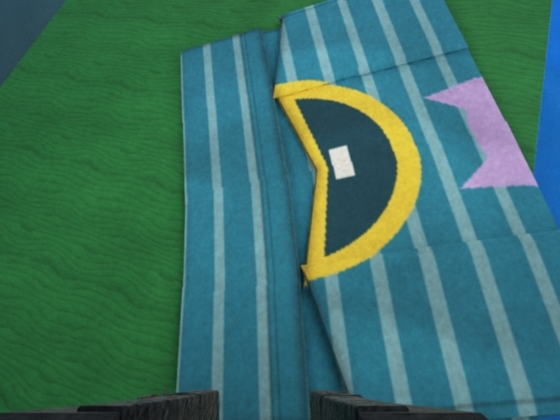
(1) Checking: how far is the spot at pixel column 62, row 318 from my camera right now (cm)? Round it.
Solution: 25
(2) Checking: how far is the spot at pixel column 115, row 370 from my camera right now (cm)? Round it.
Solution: 23
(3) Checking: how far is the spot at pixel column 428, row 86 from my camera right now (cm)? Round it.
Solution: 25
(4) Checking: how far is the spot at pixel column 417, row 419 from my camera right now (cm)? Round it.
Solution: 7
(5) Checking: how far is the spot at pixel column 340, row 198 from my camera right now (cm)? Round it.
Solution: 23
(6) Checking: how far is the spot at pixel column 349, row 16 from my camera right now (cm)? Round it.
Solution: 29
